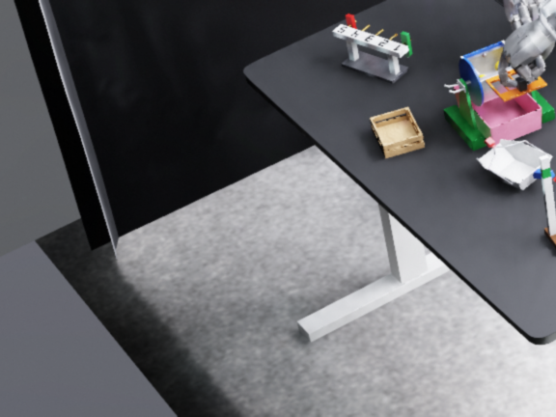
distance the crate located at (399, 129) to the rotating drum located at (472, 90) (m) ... 0.20
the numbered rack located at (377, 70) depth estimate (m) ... 4.48
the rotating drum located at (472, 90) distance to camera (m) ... 4.20
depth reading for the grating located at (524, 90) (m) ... 4.07
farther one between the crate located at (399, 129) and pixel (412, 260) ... pixel (412, 260)
